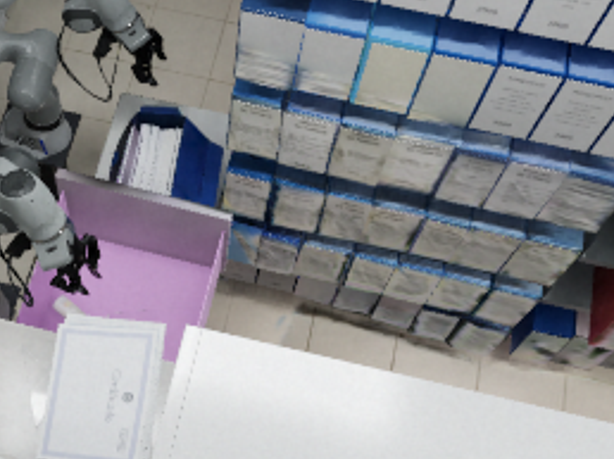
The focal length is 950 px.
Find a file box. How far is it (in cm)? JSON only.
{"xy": [334, 58], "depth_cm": 208.2}
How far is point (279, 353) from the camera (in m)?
1.373
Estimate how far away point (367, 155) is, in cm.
237.3
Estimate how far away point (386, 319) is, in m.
3.368
